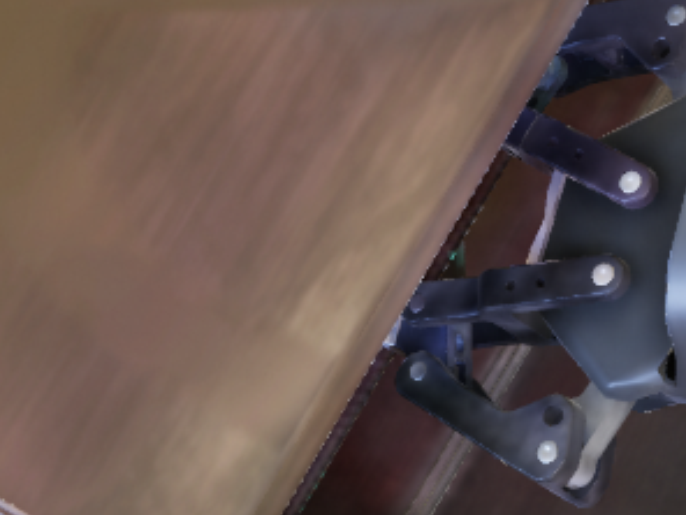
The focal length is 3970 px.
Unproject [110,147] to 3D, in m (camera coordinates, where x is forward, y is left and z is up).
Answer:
(0.993, 0.058, 0.028)

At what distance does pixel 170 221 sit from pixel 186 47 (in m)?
0.045

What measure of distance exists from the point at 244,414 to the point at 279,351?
1.8 cm

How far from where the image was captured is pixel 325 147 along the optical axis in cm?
99.1

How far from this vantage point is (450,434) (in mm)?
1225

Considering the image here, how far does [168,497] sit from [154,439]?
15mm

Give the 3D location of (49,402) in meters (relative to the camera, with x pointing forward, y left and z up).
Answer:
(0.981, 0.072, -0.036)

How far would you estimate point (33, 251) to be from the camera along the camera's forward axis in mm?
989

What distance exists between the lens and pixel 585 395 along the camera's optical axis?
103.5 centimetres

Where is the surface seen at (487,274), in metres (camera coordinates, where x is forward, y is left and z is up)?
(1.047, -0.038, -0.005)

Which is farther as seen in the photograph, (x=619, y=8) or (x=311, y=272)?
(x=619, y=8)

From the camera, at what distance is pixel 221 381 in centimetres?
98.0

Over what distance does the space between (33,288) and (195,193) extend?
4.7 centimetres

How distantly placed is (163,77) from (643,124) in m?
0.134

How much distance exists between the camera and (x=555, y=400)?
102.9 cm

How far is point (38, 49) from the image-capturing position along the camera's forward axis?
0.999 meters

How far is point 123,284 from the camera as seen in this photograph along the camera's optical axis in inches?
38.82

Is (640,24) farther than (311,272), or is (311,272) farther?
(640,24)

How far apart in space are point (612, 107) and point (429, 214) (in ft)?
0.878

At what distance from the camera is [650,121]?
3.428 ft
